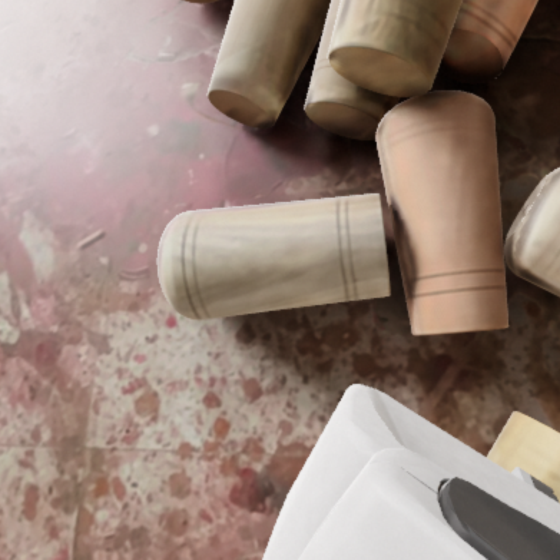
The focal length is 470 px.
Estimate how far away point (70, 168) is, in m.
0.355
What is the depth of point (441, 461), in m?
0.125
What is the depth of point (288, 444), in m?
0.282
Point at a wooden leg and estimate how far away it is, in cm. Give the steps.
Position in the image: (447, 261)
Opposite edges: (432, 91), (449, 333)
Size in pixels = √((449 − 432)² + (333 − 91)²) = 243 px
Actual size ≈ 12.5 cm
Depth = focal length × actual size / size in pixels = 470 × 12.5 / 243 = 24.2 cm
